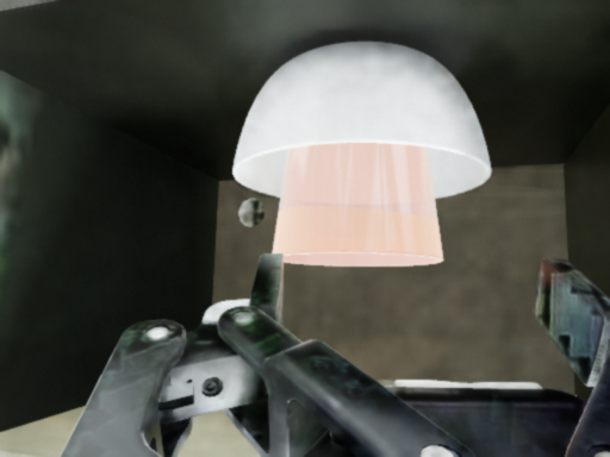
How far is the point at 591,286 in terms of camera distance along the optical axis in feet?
0.451

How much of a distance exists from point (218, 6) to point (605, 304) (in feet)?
0.520

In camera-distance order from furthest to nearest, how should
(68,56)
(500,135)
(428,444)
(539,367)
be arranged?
(539,367) > (500,135) > (68,56) > (428,444)

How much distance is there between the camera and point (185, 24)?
0.633ft

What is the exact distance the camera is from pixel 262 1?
17.7cm

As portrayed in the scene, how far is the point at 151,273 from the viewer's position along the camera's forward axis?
0.353m

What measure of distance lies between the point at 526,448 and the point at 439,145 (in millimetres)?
115

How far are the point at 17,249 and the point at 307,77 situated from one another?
0.555 ft

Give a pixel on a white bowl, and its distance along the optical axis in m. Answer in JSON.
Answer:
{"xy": [428, 113], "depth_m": 0.178}

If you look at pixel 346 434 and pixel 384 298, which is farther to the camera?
pixel 384 298

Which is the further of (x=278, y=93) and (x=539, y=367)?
(x=539, y=367)

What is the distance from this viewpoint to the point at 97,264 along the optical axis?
299 millimetres

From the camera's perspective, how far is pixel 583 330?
0.435 ft

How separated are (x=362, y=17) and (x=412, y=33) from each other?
24mm

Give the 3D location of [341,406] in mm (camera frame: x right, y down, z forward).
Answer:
(6, 30, 82)

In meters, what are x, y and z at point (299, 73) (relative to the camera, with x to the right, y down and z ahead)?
(-0.002, -0.061, 0.192)

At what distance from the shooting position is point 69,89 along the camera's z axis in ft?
0.846

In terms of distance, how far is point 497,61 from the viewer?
0.217 metres
